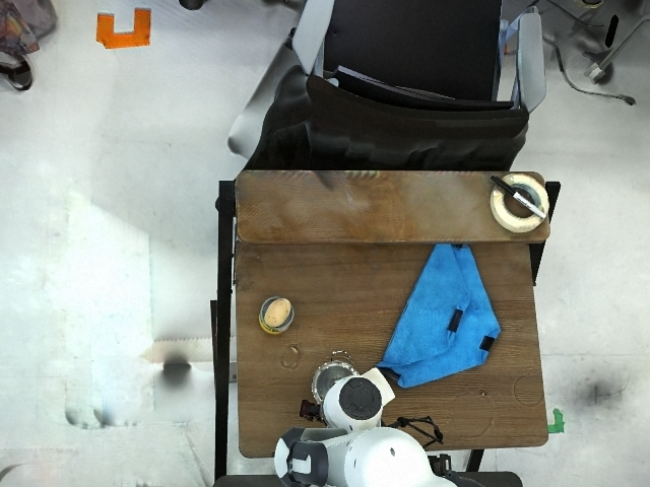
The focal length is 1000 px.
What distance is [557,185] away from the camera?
6.658 feet

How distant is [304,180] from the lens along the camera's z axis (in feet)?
6.45

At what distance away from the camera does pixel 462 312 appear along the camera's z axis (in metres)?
2.05

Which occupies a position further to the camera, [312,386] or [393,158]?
[393,158]

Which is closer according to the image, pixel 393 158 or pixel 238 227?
pixel 238 227

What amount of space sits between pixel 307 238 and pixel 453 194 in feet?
1.03

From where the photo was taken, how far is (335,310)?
2030mm

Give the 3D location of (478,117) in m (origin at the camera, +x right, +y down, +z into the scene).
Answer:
(0.324, -0.266, 2.091)

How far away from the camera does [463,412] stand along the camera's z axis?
6.583 ft

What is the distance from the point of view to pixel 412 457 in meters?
1.27

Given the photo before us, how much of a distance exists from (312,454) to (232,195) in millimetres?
670

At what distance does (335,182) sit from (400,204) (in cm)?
13.6

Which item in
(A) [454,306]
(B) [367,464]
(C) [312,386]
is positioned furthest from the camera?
(A) [454,306]

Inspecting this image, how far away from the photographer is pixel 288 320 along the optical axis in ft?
6.43

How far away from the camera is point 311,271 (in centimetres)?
204.6

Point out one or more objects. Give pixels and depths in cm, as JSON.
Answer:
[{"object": "blue cloth", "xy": [451, 329], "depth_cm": 203.7}, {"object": "cream tape roll", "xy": [502, 212], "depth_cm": 197.4}, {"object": "light brown potato", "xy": [283, 308], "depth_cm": 193.4}]

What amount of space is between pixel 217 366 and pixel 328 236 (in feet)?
1.61

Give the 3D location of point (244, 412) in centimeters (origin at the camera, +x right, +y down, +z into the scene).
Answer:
(-15.8, 33.0, 194.9)
